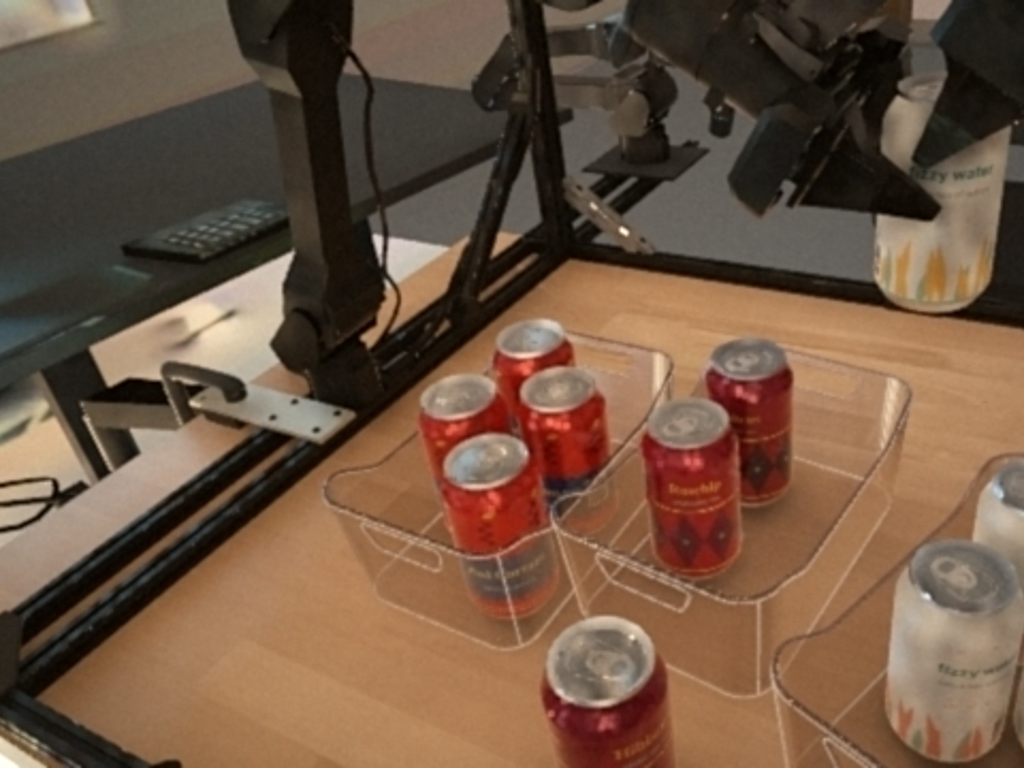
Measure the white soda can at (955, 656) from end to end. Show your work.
Actual span ≈ 12.5 cm
Opposite edges: (946, 761), (966, 540)
Span in the image = √((966 − 946)² + (761 − 540)²) = 222 px
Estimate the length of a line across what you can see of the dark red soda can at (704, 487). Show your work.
Actual span ≈ 6.3 cm
Opposite edges: (646, 491), (740, 486)
Span in the image = √((740 − 646)² + (491 − 486)²) = 94 px
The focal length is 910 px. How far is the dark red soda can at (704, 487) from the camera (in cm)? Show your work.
Depth = focal length × actual span / span in the image = 910 × 6.3 / 94 = 61.0 cm
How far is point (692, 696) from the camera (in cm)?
57.8
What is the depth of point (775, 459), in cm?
68.5
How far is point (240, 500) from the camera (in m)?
0.761
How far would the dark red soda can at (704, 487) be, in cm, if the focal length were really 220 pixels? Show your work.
Depth = focal length × actual span / span in the image = 220 × 6.3 / 94 = 14.7 cm
